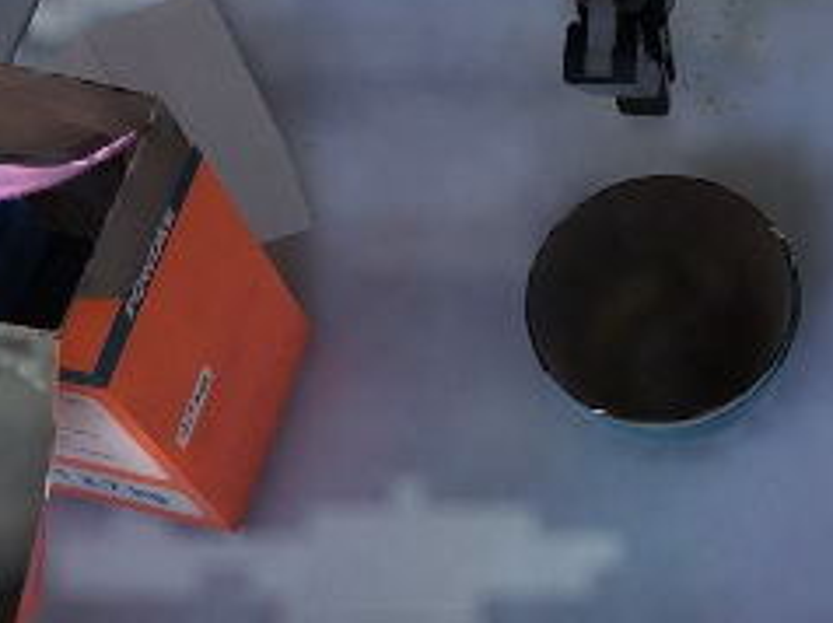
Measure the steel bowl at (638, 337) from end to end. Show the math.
Actual size ≈ 11.6 cm
Endpoints: (525, 302), (798, 302)
Apparent size = 798 - 525 = 273 px
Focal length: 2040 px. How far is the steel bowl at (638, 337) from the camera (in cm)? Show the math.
Distance from the camera = focal length * actual size / apparent size = 2040 * 11.6 / 273 = 86.7 cm
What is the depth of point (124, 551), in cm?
91.3
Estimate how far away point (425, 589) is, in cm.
88.3
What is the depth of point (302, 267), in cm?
96.9
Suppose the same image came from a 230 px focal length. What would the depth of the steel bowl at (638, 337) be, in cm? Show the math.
Distance from the camera = focal length * actual size / apparent size = 230 * 11.6 / 273 = 9.8 cm
